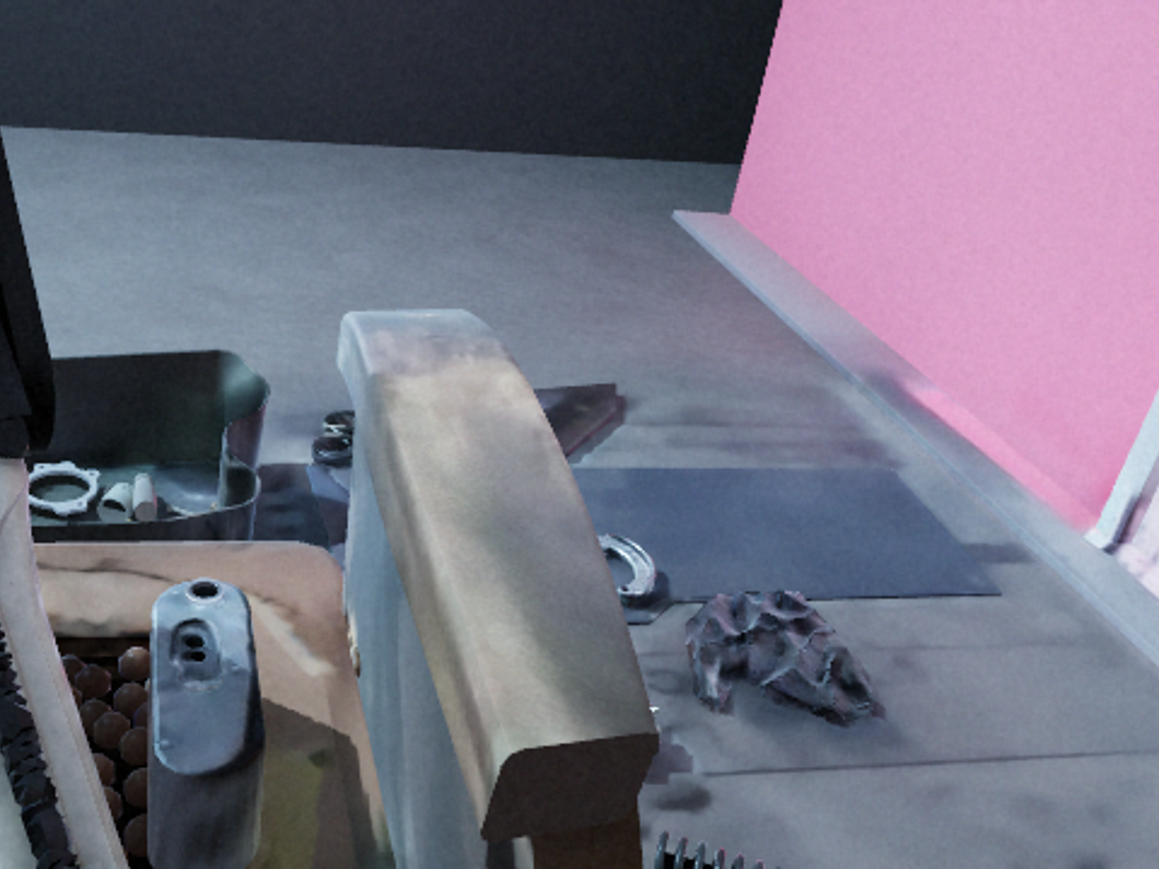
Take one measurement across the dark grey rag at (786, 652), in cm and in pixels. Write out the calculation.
Physical size ≈ 20.9 cm
Endpoints: (685, 643), (852, 658)
Apparent size = √((852 − 685)² + (658 − 643)²) = 168 px
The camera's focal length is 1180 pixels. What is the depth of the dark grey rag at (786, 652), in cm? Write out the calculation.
Depth = focal length × physical size / apparent size = 1180 × 20.9 / 168 = 146.8 cm
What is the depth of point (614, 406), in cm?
203.3
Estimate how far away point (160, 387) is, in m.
1.658
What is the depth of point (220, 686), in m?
0.566
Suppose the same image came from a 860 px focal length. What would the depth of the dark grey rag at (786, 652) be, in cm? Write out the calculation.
Depth = focal length × physical size / apparent size = 860 × 20.9 / 168 = 107.0 cm
